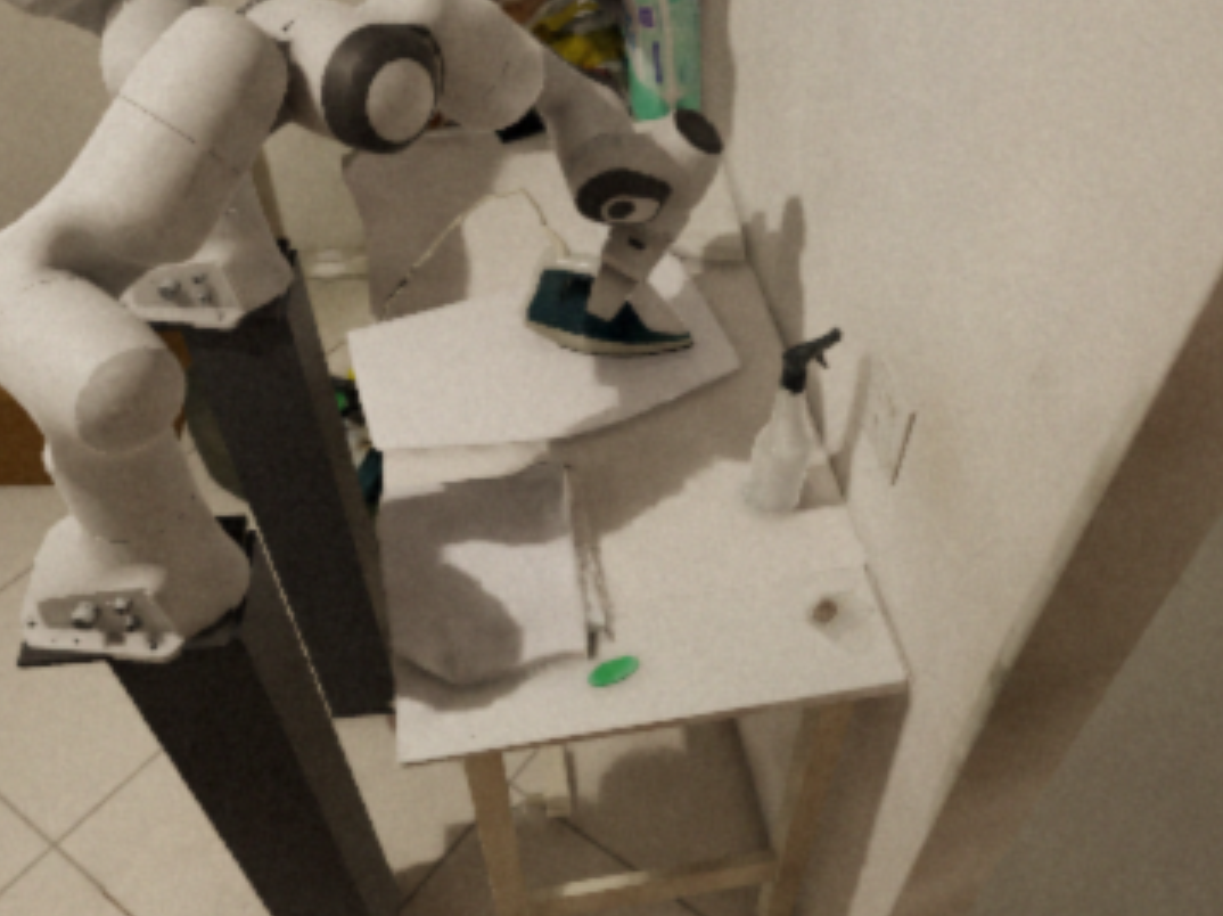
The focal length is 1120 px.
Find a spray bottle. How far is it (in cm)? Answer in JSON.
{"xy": [777, 439], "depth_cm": 126.8}
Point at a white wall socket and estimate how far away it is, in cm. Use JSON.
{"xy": [886, 422], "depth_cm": 118.3}
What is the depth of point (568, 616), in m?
1.224
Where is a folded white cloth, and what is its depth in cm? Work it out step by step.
Location: (510, 548)
Edges: (386, 592), (587, 557)
Size in the image = √((587 - 386)² + (592 - 557)²) = 204 px
True size ≈ 23.3 cm
Distance from the camera = focal length · true size / size in the image = 1120 · 23.3 / 204 = 127.9 cm
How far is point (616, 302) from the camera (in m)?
1.377
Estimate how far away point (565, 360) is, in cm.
152.1
